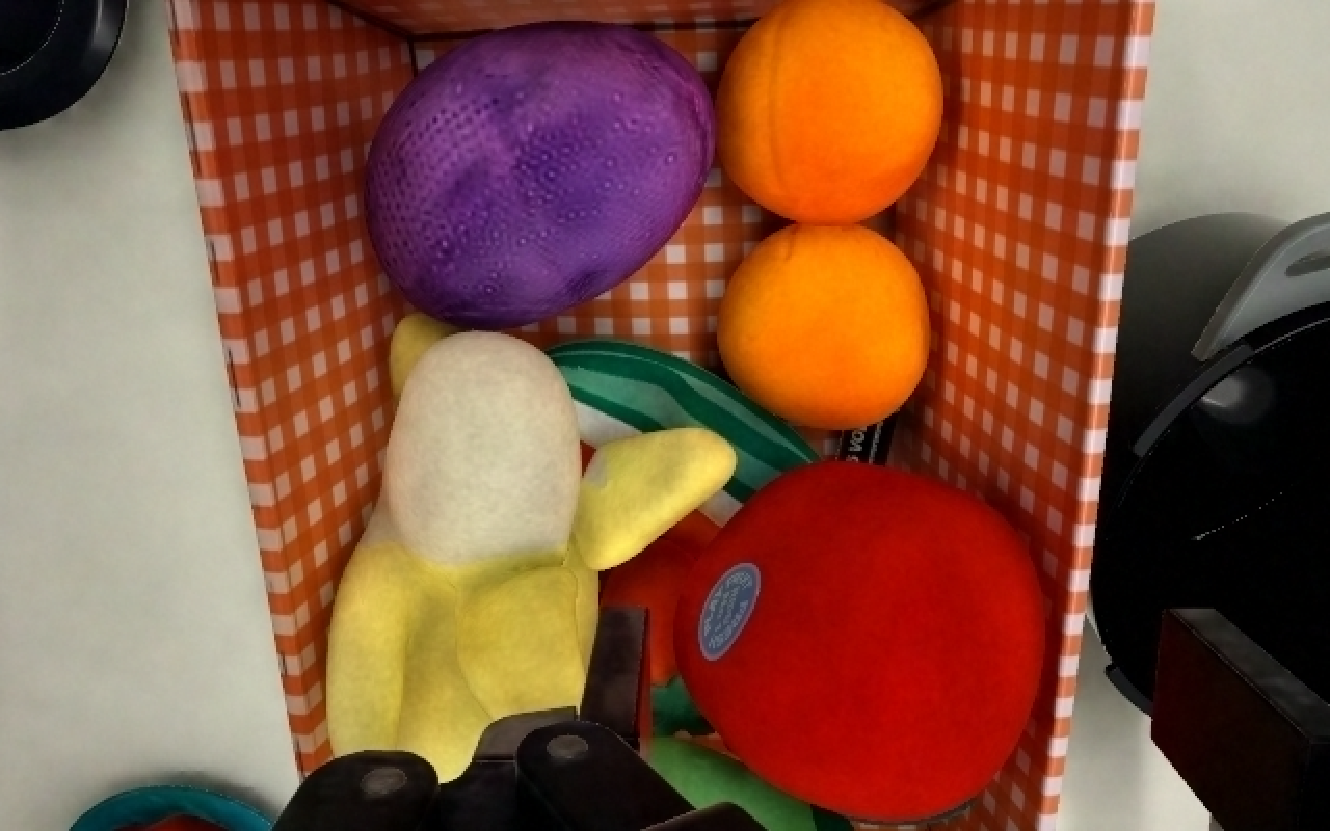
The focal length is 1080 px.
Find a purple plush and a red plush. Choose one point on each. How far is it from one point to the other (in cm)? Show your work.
Purple plush: pixel (516, 123), depth ≈ 22.8 cm
Red plush: pixel (826, 595), depth ≈ 21.8 cm
Offset in the image plane ≈ 11.7 cm
Depth offset = 22.8 − 21.8 = 1.0 cm
Distance = √(offset in the image plane² + depth offset²) = √(11.7² + 1.0²) = 11.7 cm
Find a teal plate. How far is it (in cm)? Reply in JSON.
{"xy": [131, 809], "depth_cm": 37.4}
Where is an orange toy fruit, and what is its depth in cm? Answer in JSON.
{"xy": [830, 73], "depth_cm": 23.9}
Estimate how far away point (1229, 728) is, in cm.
13.5
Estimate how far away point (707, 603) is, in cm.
24.3
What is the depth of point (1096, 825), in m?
0.367
